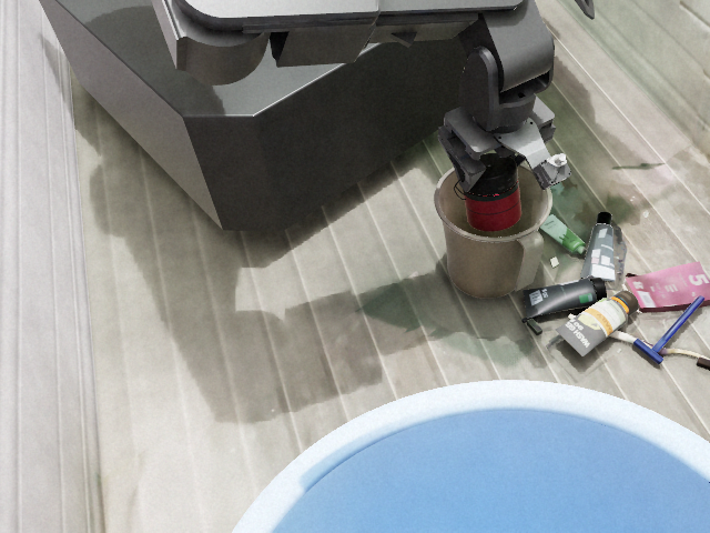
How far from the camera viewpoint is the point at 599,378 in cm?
85.6

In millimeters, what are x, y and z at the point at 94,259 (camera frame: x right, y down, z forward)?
(-390, -11, 1047)

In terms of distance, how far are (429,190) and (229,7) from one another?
58.1cm

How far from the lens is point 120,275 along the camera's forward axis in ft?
3.356

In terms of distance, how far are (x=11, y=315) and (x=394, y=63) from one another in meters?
0.559

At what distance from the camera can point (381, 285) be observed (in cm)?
97.1

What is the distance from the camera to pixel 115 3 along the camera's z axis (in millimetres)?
1002

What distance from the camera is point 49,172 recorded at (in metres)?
0.995

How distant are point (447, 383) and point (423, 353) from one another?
5.2cm

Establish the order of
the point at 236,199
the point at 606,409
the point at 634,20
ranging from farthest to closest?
the point at 634,20 → the point at 236,199 → the point at 606,409

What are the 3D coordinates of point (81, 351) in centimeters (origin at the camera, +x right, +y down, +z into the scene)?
(-35.0, 10.9, 89.4)

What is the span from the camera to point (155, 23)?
3.152ft

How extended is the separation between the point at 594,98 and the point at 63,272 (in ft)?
2.865

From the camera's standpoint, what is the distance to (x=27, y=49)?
1.079m

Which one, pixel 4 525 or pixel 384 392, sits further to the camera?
pixel 384 392

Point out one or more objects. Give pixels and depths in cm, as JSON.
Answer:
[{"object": "black tube", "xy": [582, 295], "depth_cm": 89.8}, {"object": "blue razor", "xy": [666, 338], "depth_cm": 86.2}, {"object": "red cylinder", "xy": [480, 215], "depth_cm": 82.7}]

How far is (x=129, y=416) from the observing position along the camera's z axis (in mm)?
880

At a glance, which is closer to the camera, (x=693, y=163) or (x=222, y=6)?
(x=222, y=6)
